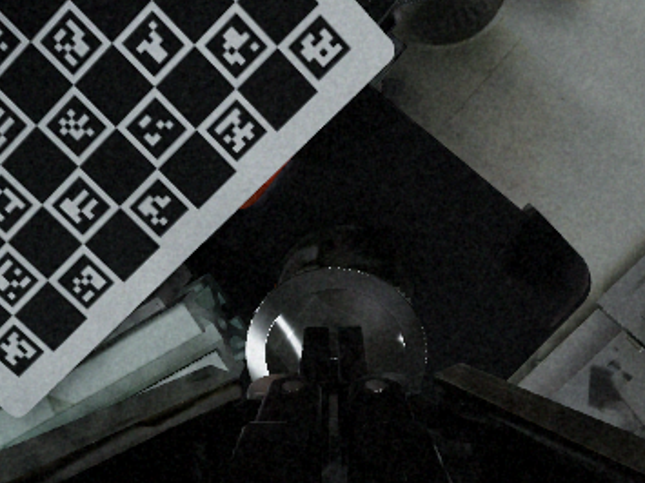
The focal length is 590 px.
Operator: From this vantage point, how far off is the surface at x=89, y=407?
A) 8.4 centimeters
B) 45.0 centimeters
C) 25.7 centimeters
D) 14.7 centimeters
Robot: C)
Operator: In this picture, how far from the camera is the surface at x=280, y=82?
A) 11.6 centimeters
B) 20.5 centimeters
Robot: B)
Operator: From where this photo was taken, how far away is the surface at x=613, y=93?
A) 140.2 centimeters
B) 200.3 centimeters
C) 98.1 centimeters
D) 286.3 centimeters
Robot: C)
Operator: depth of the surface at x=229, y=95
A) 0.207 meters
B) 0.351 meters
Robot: A)
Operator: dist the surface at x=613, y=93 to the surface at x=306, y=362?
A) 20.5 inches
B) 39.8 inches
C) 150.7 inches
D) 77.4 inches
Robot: B)
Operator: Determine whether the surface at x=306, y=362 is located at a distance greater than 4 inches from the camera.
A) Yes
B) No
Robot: A)
